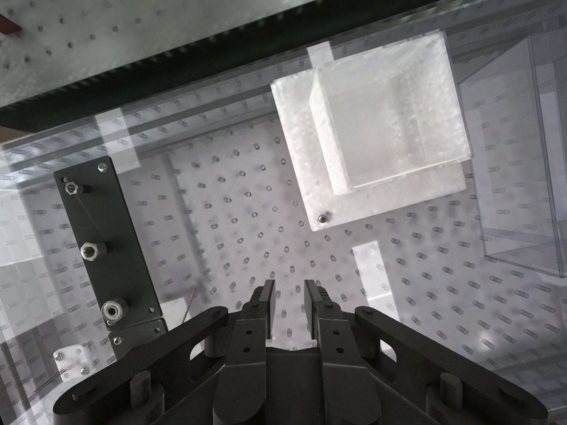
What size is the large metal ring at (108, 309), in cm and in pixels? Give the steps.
Real span ~ 2.4 cm
Opposite edges: (109, 300), (120, 319)
Span in the image = sqrt((120 - 109)**2 + (319 - 300)**2) = 22 px
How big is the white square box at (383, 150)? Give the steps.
Real span ~ 15.4 cm
Opposite edges: (356, 53), (400, 207)
Span in the image = sqrt((400 - 356)**2 + (207 - 53)**2) = 160 px
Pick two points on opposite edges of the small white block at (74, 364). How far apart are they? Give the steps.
Real span ~ 4.1 cm
Opposite edges: (69, 346), (79, 377)
Span in the image = sqrt((79 - 69)**2 + (377 - 346)**2) = 33 px
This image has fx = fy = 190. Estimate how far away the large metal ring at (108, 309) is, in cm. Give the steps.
Depth = focal length * real span / span in the image = 190 * 2.4 / 22 = 20.7 cm
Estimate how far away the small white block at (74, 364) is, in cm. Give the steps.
Depth = focal length * real span / span in the image = 190 * 4.1 / 33 = 23.6 cm
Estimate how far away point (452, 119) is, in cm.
16.7
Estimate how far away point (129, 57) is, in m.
0.20
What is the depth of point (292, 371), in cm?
6.2
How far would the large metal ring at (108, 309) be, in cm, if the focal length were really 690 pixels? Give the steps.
Depth = focal length * real span / span in the image = 690 * 2.4 / 22 = 75.3 cm
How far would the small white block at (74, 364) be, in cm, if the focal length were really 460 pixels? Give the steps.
Depth = focal length * real span / span in the image = 460 * 4.1 / 33 = 57.2 cm
